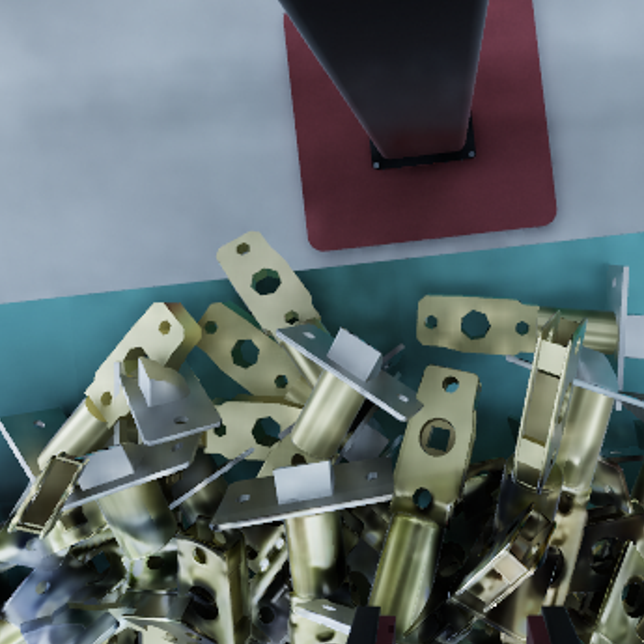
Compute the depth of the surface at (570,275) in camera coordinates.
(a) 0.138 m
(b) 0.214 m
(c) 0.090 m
(b)

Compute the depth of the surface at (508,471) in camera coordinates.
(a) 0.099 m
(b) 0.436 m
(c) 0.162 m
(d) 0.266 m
(c)

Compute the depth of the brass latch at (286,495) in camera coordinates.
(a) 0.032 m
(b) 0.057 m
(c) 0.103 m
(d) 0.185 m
(d)

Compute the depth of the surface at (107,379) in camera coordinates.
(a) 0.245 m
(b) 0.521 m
(a)

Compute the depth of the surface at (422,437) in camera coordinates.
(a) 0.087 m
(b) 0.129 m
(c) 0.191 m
(c)

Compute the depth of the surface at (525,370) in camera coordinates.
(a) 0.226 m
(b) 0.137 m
(a)

